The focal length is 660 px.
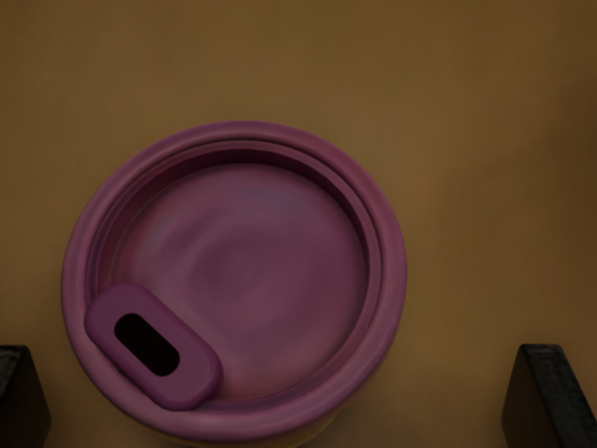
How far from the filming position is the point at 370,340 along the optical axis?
89 millimetres

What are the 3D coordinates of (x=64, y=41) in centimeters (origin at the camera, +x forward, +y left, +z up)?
(18.9, 6.7, 5.2)

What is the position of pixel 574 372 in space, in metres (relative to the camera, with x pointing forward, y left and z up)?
(0.142, -0.060, -0.032)

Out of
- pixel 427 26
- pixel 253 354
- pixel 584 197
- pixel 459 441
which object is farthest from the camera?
pixel 427 26

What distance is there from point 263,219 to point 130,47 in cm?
10.6

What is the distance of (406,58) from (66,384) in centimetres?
12.0

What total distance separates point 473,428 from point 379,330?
0.061 m

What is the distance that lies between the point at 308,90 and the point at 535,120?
0.060 metres

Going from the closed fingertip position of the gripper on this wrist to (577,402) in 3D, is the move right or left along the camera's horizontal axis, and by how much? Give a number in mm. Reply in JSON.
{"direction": "right", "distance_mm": 48}

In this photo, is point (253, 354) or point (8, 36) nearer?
point (253, 354)

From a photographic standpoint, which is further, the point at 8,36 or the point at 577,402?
the point at 8,36

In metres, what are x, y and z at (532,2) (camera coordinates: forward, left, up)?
(0.189, -0.067, 0.064)

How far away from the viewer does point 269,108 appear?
0.176 m

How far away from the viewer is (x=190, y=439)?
8.5 cm

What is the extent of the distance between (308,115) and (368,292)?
9.0 centimetres

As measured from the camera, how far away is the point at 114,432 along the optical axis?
0.140 meters

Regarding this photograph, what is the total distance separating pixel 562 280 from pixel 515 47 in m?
0.069

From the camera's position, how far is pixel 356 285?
0.098 meters

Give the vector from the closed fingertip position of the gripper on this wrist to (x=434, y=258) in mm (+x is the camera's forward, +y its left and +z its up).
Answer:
(22, -36, 13)

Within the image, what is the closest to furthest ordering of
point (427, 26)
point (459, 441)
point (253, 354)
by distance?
point (253, 354) < point (459, 441) < point (427, 26)

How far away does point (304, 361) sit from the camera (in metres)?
0.093

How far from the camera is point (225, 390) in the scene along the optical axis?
92 mm

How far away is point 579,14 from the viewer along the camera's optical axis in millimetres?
187

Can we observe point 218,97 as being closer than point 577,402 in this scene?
No

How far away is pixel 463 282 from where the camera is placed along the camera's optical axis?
152 mm

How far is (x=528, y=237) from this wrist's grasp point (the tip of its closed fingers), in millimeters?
66

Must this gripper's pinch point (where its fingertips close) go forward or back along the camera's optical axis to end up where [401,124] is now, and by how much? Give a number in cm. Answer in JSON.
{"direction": "forward", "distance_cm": 4.0}
